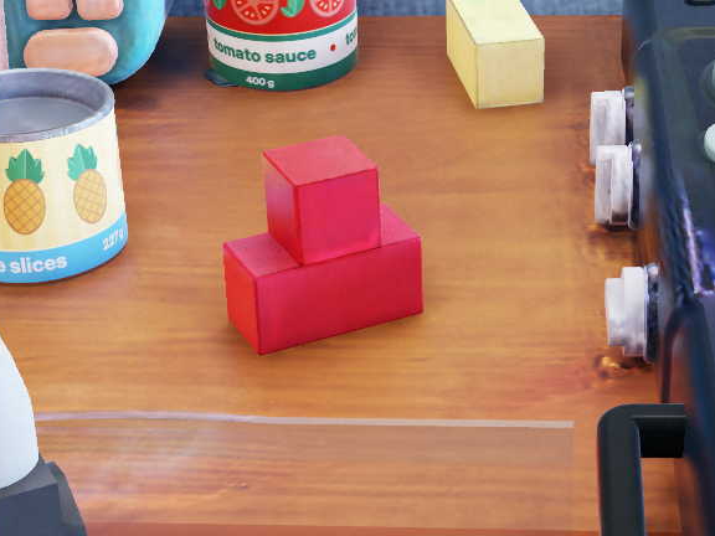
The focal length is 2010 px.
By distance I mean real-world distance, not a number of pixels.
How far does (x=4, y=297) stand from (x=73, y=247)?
0.098 feet

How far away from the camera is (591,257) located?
0.714m

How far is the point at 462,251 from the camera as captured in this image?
721mm

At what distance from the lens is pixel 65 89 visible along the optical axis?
73.5cm

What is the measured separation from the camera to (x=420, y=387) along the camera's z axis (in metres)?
0.642

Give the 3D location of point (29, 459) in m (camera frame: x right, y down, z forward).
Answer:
(-0.056, 0.033, 0.344)

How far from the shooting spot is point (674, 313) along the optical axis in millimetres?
602

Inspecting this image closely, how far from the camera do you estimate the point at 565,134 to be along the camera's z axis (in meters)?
0.804

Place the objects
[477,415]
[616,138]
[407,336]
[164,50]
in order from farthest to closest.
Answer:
1. [164,50]
2. [616,138]
3. [407,336]
4. [477,415]

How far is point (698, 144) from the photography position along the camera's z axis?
0.697 metres

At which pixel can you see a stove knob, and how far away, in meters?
(621, 293), 0.645 meters

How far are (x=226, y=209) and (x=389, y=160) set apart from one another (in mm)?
72

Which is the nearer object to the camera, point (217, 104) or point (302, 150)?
point (302, 150)

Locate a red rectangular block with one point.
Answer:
(374, 295)

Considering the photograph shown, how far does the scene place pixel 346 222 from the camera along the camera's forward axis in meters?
0.652

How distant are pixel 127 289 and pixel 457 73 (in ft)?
0.718

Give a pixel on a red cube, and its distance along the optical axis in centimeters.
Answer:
[330,192], 64.5 centimeters

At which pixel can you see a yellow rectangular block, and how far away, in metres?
[490, 66], 0.819 metres

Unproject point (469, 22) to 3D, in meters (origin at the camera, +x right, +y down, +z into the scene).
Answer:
(0.047, -0.102, 0.835)

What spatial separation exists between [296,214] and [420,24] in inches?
11.34

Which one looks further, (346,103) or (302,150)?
(346,103)
